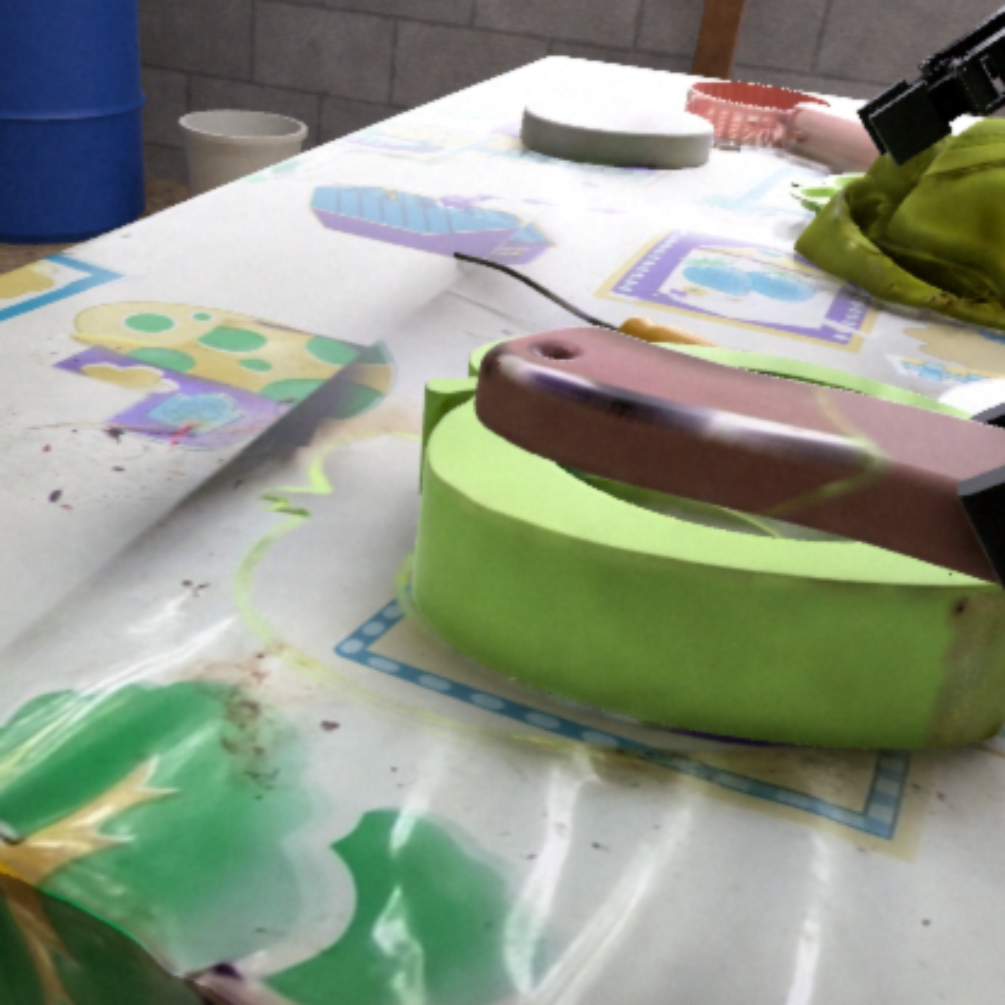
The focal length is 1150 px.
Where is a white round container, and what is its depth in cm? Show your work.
Location: (661, 146)
Endpoints: (522, 126), (710, 141)
Size in the image = √((710 - 522)² + (141 - 126)²) = 189 px
Actual size ≈ 12.3 cm
Distance = focal length × actual size / size in the image = 1150 × 12.3 / 189 = 74.8 cm
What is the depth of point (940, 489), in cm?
15.5
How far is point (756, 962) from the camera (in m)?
0.20
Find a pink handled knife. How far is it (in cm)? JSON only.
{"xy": [729, 426], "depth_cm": 16.4}
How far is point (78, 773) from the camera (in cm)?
23.0
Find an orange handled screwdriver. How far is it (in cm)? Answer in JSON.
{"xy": [661, 333], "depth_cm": 43.7}
